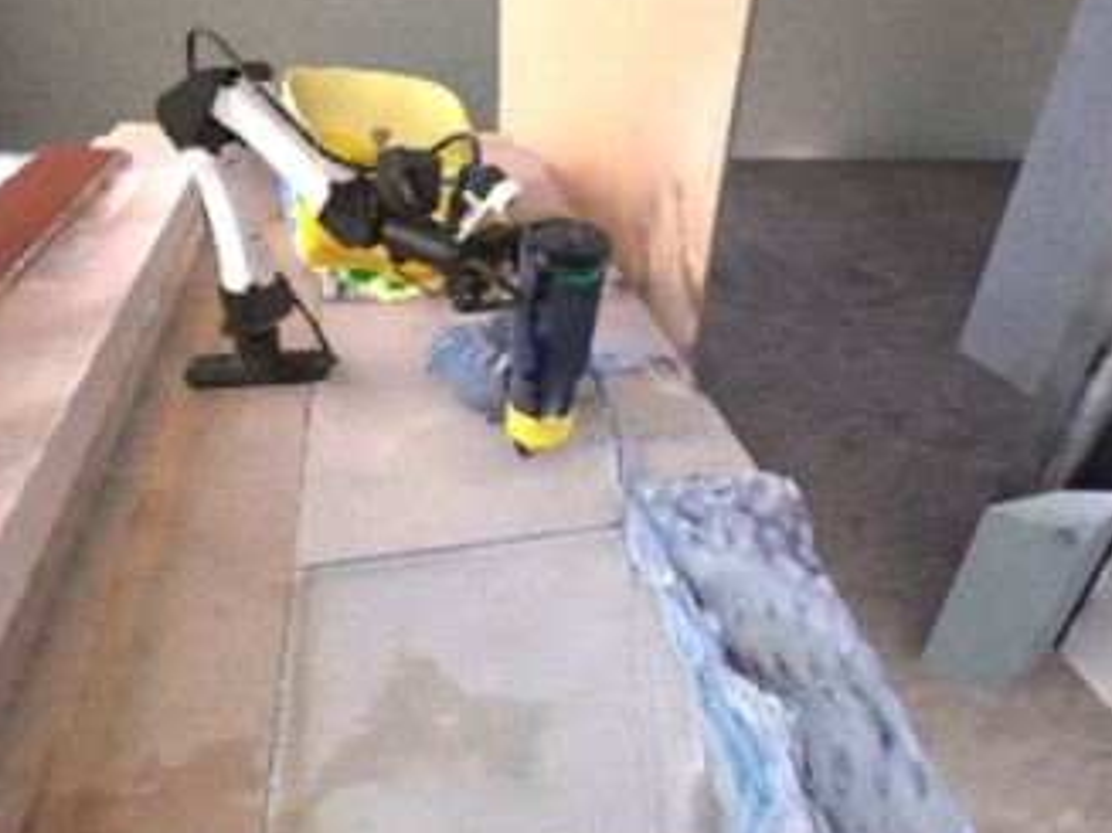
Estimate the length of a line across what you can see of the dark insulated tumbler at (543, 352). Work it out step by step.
Real size ~ 8.9 cm
Edge pixels: (510, 346), (588, 361)
Size in the image = sqrt((588 - 510)**2 + (361 - 346)**2) = 79 px
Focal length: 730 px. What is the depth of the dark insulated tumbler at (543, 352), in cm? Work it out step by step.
Distance = focal length * real size / size in the image = 730 * 8.9 / 79 = 82.2 cm
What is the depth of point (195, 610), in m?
0.734
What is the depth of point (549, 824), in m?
0.593
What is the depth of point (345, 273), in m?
1.371
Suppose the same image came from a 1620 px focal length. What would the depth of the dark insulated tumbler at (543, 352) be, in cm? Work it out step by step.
Distance = focal length * real size / size in the image = 1620 * 8.9 / 79 = 182.5 cm
